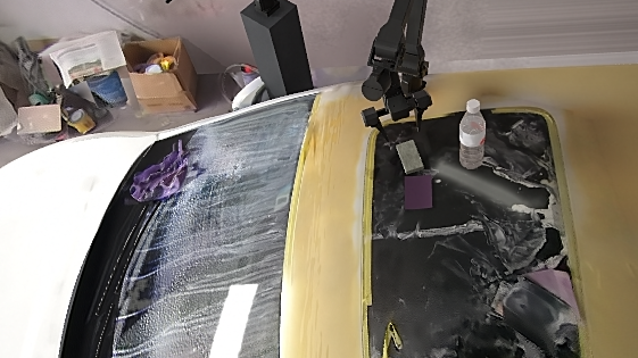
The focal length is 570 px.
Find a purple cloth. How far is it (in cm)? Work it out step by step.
Pixel: (174, 161)
Edges: (136, 199), (189, 157)
Apparent span = sqrt((189 - 136)^2 + (199 - 157)^2) = 68 px
Real span ≈ 26.7 cm
Depth = focal length * real span / apparent span = 570 * 26.7 / 68 = 223.8 cm
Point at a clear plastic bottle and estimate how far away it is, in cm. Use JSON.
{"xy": [470, 122], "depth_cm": 142.4}
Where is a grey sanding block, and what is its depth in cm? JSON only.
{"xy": [409, 157], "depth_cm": 161.6}
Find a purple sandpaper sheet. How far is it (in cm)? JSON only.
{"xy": [419, 199], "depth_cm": 156.0}
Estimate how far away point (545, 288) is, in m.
1.395
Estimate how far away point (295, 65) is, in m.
2.150
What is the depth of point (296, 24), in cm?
202.6
